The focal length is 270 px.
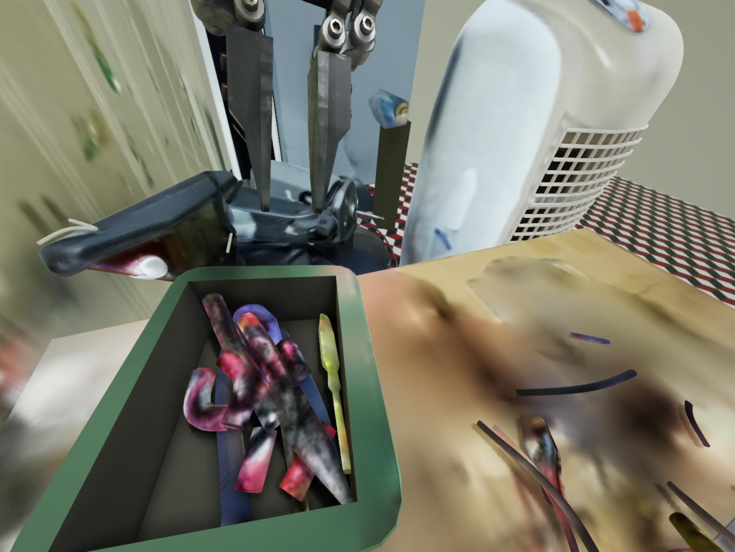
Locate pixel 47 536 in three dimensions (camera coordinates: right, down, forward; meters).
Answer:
(-0.111, 0.090, 0.092)

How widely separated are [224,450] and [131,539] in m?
0.048

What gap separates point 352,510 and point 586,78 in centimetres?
55.1

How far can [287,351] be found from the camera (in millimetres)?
179

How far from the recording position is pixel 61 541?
0.094m

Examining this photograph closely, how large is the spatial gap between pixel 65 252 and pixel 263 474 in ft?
0.741

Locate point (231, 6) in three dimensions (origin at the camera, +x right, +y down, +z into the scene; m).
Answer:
(-0.047, -0.093, 0.092)

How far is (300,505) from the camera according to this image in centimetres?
13.7

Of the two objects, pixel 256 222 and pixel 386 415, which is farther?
pixel 256 222

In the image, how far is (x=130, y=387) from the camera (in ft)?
0.433

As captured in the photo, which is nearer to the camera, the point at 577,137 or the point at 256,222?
the point at 256,222

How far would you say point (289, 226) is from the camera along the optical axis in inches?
15.54

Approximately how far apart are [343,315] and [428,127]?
1.715 ft

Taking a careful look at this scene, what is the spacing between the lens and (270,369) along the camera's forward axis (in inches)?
6.34

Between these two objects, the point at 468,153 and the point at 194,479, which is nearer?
the point at 194,479

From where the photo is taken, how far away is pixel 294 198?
0.436 metres

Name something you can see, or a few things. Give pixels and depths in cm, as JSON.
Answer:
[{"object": "yellow screwdriver", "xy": [332, 368], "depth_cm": 18.6}, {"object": "pliers", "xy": [267, 398], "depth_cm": 15.1}]

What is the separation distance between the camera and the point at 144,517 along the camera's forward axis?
0.136 metres
